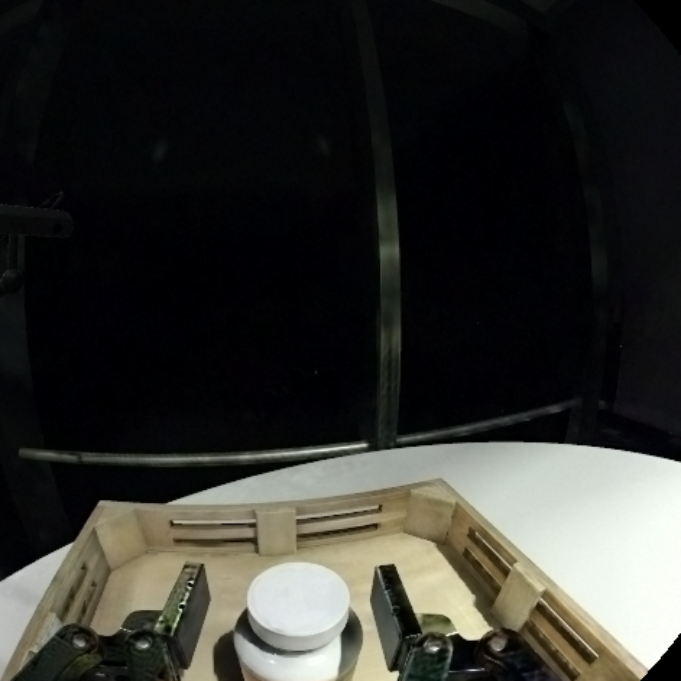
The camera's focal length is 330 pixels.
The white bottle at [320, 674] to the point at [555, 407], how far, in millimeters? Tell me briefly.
Estimated: 1150mm.
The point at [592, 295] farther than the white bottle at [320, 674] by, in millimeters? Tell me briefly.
869mm farther.
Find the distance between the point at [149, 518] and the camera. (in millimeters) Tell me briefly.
Roughly 202mm from the viewpoint.
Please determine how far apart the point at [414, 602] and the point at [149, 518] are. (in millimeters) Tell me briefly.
Around 211mm.
